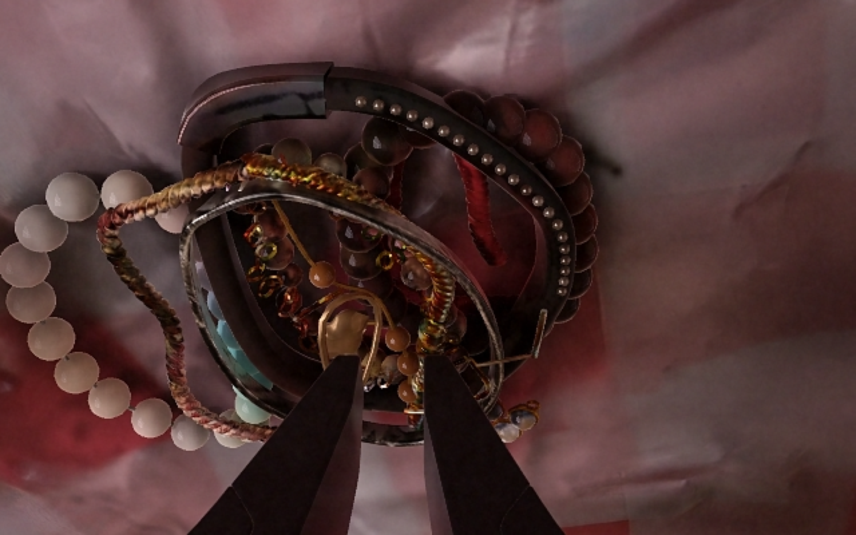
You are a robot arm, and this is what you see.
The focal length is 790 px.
How much more must the gripper move forward for its fingers to be level with the silver bangle at (375,221), in mm?
Answer: 17 mm.
State whether the bracelet at (282,250) appears left or right of the gripper.
[a] left [b] right
Answer: a
Tell me the along-axis distance from the gripper's tips to the black studded bracelet at (281,94).
[a] 28 mm [b] 14 mm
Answer: a
Am I, at my fingertips, closer than 20 mm to the spot at pixel (451,56)?
[a] No [b] Yes
Answer: a
